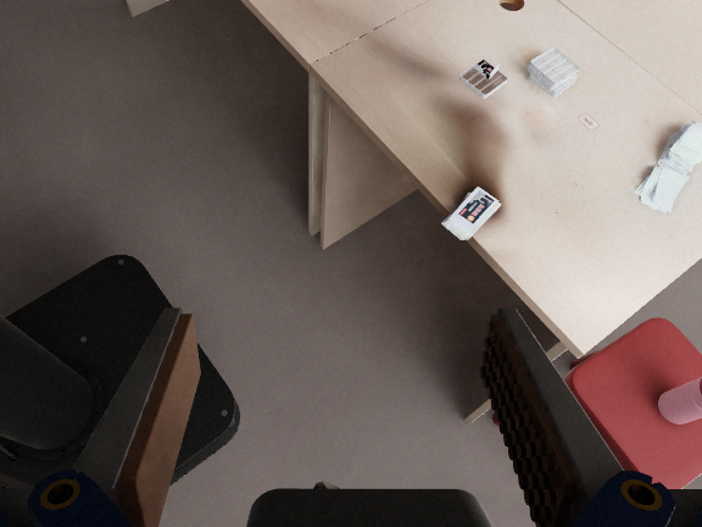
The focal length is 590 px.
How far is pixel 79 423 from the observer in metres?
1.103

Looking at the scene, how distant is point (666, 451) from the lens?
1140mm

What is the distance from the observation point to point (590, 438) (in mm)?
114

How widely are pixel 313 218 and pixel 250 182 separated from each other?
0.296m

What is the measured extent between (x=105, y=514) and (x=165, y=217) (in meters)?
1.794

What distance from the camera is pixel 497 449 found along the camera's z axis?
1557 millimetres

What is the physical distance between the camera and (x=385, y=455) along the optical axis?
1530 millimetres

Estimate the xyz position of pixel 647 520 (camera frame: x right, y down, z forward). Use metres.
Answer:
(0.046, 0.039, 0.093)

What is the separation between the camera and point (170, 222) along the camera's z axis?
178.5cm

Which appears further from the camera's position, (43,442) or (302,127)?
(302,127)

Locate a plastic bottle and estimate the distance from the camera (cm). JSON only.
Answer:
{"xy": [691, 398], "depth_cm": 107.2}

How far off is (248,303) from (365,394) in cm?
42.3

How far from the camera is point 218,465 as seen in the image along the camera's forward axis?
1490 mm

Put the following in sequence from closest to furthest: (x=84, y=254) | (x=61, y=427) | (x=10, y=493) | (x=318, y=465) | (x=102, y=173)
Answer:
(x=10, y=493), (x=61, y=427), (x=318, y=465), (x=84, y=254), (x=102, y=173)

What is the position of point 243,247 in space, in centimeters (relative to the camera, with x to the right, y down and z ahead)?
(-32.8, -5.0, 176.5)

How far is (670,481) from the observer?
111.7cm

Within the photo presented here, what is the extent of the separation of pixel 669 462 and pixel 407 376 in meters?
0.666

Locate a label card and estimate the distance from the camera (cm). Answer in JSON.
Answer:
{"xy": [472, 205], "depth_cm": 97.3}

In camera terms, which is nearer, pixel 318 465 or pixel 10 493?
pixel 10 493

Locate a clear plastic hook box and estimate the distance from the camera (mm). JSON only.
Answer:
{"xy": [479, 82], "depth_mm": 1104}
